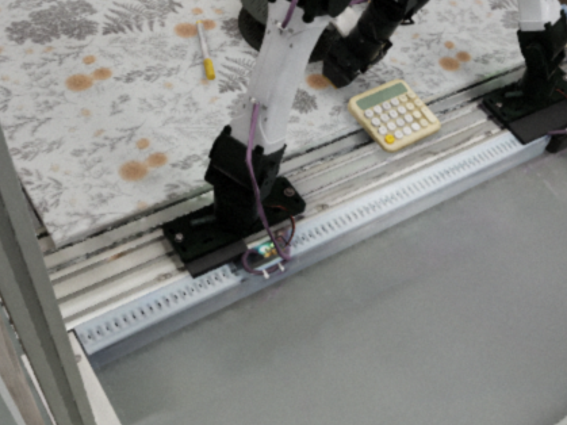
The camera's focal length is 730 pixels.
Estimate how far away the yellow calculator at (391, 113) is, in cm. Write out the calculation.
Actual span ≈ 12.7 cm
Edge pixels: (370, 89), (416, 142)
Span in the image = √((416 − 370)² + (142 − 89)²) = 70 px
Depth = focal length × actual span / span in the image = 730 × 12.7 / 70 = 132.4 cm
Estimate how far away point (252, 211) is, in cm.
101.0
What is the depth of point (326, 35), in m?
1.351
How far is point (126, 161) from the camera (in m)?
1.095
